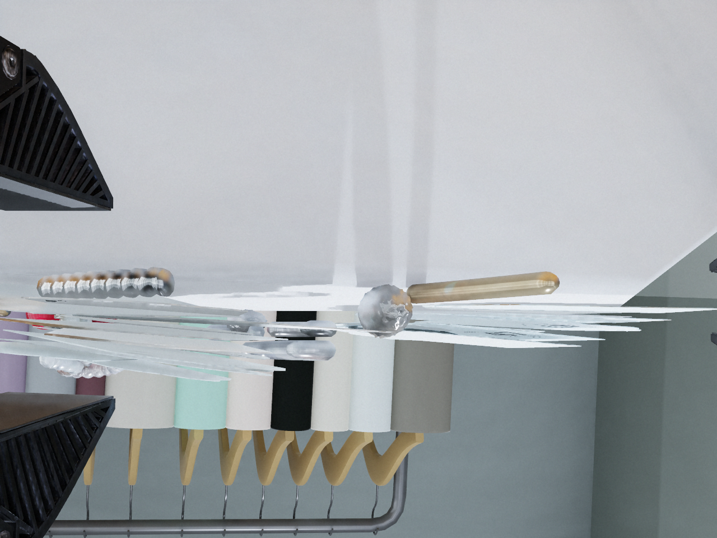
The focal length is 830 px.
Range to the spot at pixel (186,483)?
1.321 metres.
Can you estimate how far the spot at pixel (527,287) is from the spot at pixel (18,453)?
0.136 metres.
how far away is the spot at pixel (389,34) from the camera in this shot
0.264 metres.
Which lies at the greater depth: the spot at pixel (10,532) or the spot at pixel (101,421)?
The spot at pixel (101,421).
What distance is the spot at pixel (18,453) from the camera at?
0.152 metres.
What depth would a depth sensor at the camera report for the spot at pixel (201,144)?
0.249 metres.
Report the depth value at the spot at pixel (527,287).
0.229 metres.
